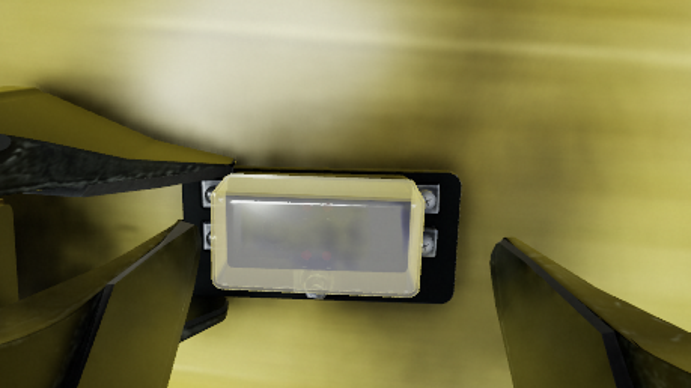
Operator: Whats the length of the clear box at (291, 217)
(A) 280 millimetres
(B) 135 millimetres
(C) 582 millimetres
(D) 65 millimetres
Robot: D
Operator: Can you estimate how wide the clear box at (291, 217) actually is?
(A) 38 millimetres
(B) 8 millimetres
(C) 82 millimetres
(D) 18 millimetres
Robot: A
